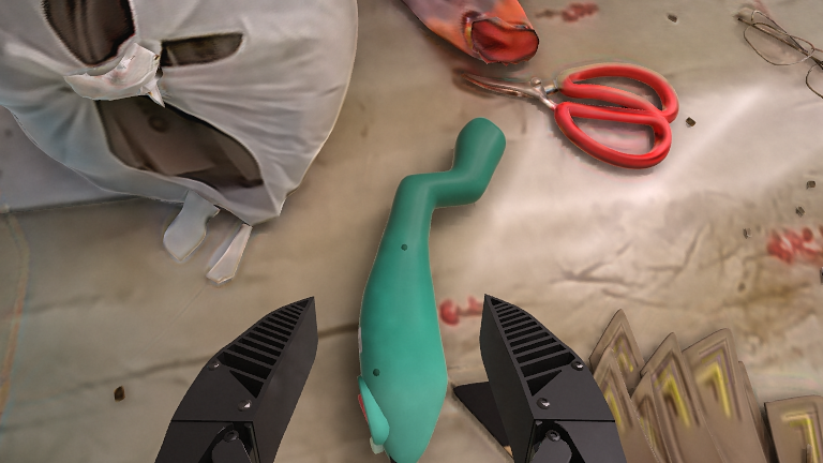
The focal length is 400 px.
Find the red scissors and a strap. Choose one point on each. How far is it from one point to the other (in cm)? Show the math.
Red scissors: pixel (652, 118), depth ≈ 32.9 cm
Strap: pixel (717, 367), depth ≈ 25.2 cm
Gap in the image plane ≈ 18.1 cm
Depth gap = 32.9 − 25.2 = 7.7 cm
Distance = √(gap in the image plane² + depth gap²) = √(18.1² + 7.7²) = 19.7 cm
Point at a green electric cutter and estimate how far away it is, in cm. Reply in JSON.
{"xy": [410, 335], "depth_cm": 22.5}
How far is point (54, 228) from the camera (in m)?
0.299
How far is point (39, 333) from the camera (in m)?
0.266
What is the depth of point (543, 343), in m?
0.137
